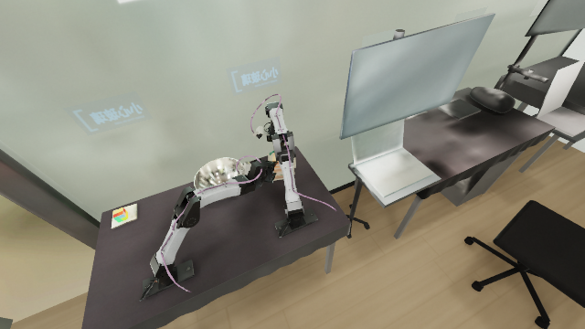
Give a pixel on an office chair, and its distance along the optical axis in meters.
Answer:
[555,247], 1.256 meters

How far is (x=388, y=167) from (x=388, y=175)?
54 millimetres

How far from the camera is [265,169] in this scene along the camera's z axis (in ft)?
3.271

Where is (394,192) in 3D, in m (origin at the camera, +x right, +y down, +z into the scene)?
(0.494, 0.135, 1.088)

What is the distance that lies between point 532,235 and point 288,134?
1.560 metres

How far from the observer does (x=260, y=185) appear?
1.022m

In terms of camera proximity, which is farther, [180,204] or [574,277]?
[574,277]

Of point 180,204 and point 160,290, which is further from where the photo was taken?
point 160,290

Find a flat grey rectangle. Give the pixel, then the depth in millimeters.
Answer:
(453, 111), 1687 millimeters

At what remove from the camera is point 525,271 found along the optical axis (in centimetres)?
148.4

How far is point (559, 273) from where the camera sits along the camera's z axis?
116.5cm

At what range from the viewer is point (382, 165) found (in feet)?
3.935

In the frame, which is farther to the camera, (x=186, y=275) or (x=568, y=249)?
(x=568, y=249)

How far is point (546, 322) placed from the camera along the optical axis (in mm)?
1358

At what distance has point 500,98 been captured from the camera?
5.240ft

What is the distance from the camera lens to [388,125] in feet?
3.816

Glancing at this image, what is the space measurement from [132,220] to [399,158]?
1500 millimetres

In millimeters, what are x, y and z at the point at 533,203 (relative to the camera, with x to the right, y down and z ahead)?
(1556, 251, 1450)

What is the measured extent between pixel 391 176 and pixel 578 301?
108.6 centimetres
